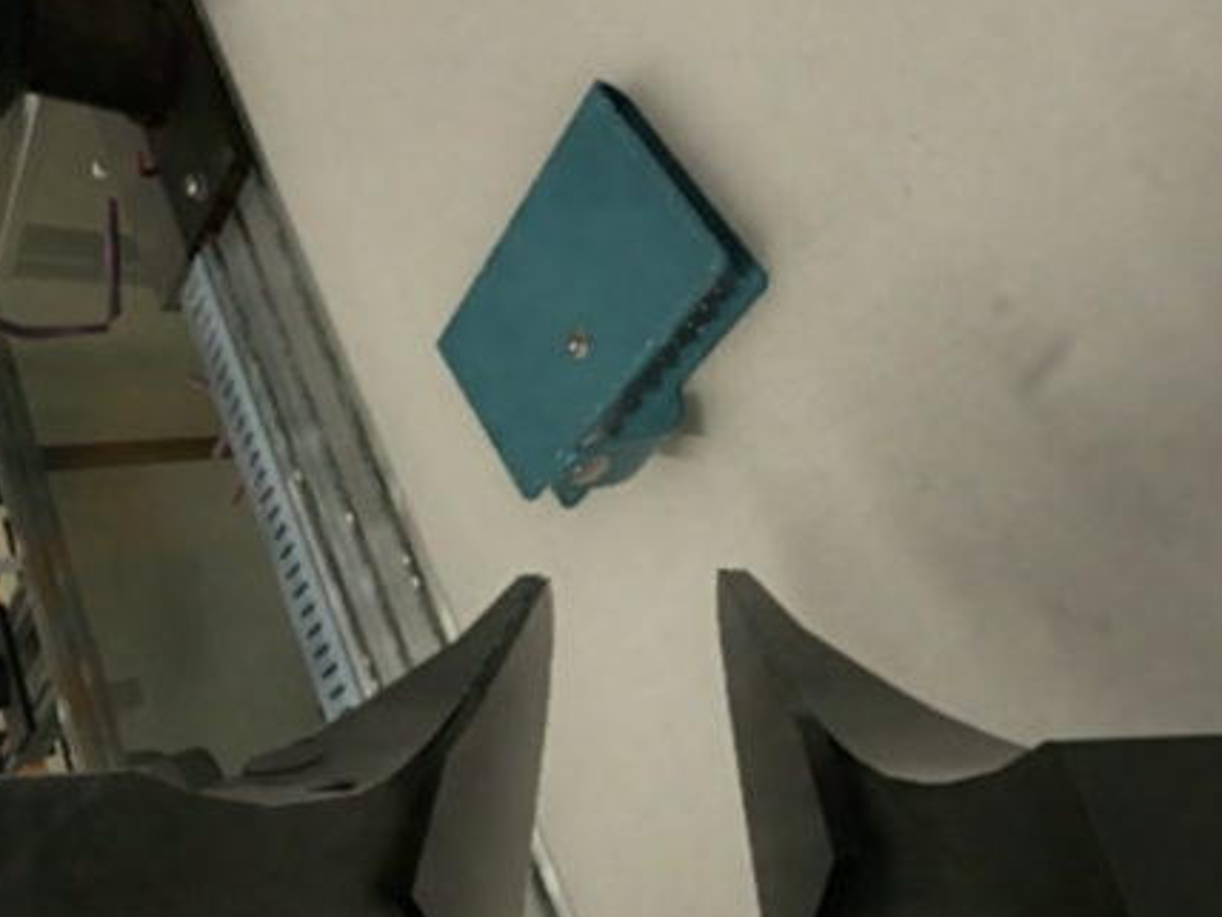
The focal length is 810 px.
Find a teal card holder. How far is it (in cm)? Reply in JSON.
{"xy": [566, 335], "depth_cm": 24.1}
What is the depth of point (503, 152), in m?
0.28
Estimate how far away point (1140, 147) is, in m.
0.16
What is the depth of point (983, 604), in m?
0.19
